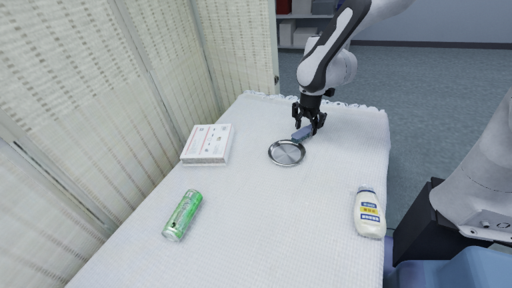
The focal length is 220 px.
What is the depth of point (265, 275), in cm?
53.3
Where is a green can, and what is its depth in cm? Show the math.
Position in the image: (182, 223)
Edge pixels: (174, 210), (191, 220)
Apparent size = √((191 − 174)² + (220 − 210)²) = 20 px
True size ≈ 5.5 cm
Distance from the camera = focal length × true size ÷ apparent size = 220 × 5.5 ÷ 20 = 60.5 cm
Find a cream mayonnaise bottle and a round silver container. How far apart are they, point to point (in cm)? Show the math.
Cream mayonnaise bottle: pixel (366, 215), depth ≈ 57.3 cm
Round silver container: pixel (283, 153), depth ≈ 83.5 cm
Difference across the image ≈ 23.9 cm
Depth difference = 83.5 − 57.3 = 26.2 cm
Distance = √(difference across the image² + depth difference²) = √(23.9² + 26.2²) = 35.5 cm
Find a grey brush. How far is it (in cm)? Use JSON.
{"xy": [299, 135], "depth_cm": 84.3}
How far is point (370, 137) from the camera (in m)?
0.858
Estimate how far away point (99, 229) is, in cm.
72.6
